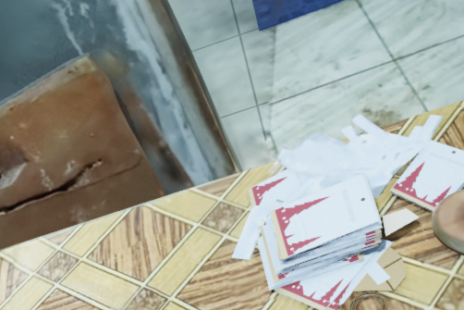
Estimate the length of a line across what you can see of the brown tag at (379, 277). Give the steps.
Actual size ≈ 4.7 cm
Opposite edges: (363, 291), (402, 259)
Size in pixels = √((402 − 363)² + (291 − 259)²) = 50 px
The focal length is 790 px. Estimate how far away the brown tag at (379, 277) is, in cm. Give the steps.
Distance from the camera = focal length × actual size ÷ size in pixels = 790 × 4.7 ÷ 50 = 74.3 cm
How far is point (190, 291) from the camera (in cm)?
75.1
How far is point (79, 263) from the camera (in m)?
0.83
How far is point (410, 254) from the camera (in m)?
0.70
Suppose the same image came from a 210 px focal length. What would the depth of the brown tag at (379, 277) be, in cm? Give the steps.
Distance from the camera = focal length × actual size ÷ size in pixels = 210 × 4.7 ÷ 50 = 19.7 cm
